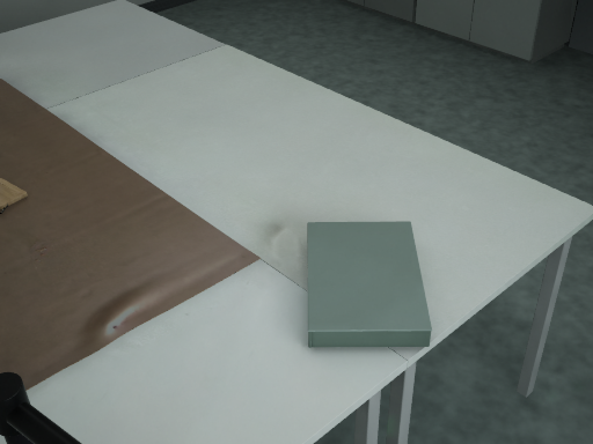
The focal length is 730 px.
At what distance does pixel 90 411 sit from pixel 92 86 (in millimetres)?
1522

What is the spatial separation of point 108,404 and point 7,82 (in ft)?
5.441

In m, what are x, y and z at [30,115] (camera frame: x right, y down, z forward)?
(-0.901, -0.363, 2.478)

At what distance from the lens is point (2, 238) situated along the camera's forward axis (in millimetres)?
1916

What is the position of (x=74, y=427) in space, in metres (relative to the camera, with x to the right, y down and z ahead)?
(-0.431, 0.400, 1.422)

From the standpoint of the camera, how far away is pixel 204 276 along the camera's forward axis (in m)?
1.776

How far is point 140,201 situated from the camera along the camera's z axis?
6.706 ft

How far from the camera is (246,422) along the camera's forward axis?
1423 millimetres

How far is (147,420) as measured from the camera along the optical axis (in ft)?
4.698

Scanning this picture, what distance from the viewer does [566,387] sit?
2.440m

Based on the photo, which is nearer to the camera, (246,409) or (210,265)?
(246,409)

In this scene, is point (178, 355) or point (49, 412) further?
point (178, 355)

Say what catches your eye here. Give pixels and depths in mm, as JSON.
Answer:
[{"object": "flat rectangular box", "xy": [381, 308], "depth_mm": 1594}]

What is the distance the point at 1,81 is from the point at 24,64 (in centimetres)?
16.2

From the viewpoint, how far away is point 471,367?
2.523 m

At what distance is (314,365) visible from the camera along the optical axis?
153.9cm

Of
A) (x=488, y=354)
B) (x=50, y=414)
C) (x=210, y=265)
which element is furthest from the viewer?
(x=488, y=354)

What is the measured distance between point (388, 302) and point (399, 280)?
8.0 cm
